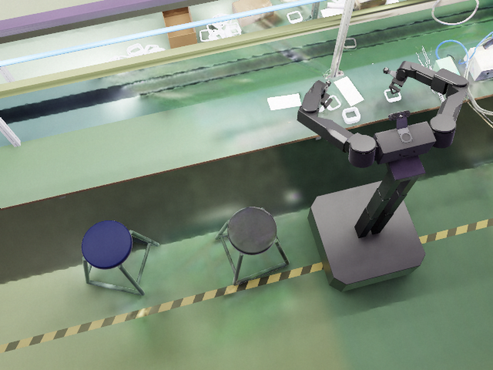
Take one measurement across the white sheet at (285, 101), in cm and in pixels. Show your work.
Real size ≈ 18.8 cm
Endpoints: (268, 104), (299, 99)
Size in the image = √((299 - 268)² + (104 - 99)²) = 31 px
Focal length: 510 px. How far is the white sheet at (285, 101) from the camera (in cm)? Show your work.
Distance from the camera = focal length × real size / size in the image = 510 × 18.8 / 31 = 309.3 cm
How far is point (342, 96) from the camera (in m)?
3.06
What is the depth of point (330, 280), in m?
3.29
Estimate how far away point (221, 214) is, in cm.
359.4
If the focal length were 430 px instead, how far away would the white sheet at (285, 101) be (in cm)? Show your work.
Distance from the camera = focal length × real size / size in the image = 430 × 18.8 / 31 = 260.8 cm
